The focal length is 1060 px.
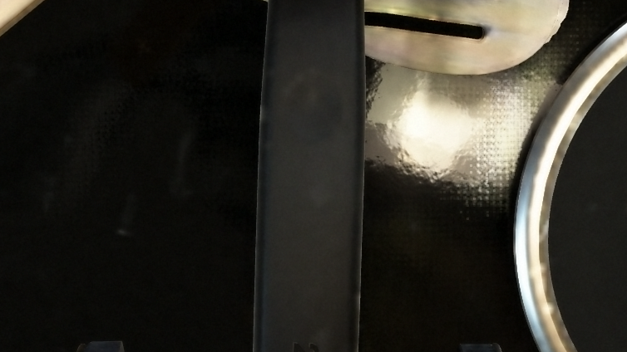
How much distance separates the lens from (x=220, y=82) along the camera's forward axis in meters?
0.358

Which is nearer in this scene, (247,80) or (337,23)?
(337,23)

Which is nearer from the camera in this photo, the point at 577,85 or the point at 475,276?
the point at 577,85

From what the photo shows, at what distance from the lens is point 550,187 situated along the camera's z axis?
346mm

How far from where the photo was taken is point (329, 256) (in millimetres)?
291

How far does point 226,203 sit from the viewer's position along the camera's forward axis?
0.364 metres

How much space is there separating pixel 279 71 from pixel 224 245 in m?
0.097

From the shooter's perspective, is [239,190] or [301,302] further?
[239,190]

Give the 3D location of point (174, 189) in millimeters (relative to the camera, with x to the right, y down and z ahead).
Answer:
(-48, 5, 365)

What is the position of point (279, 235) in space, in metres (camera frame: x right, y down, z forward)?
(-0.009, 0.016, 0.290)

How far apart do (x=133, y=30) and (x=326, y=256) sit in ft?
0.386

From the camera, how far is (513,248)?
352 mm

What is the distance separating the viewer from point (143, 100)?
0.361 m

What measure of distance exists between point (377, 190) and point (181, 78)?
77mm

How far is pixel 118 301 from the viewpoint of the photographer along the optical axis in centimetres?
37.2

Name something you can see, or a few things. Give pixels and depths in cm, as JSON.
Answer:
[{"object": "wooden slotted utensil", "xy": [534, 9], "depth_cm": 33.9}]

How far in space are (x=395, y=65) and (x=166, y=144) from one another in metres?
0.083

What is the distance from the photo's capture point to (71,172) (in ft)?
1.201
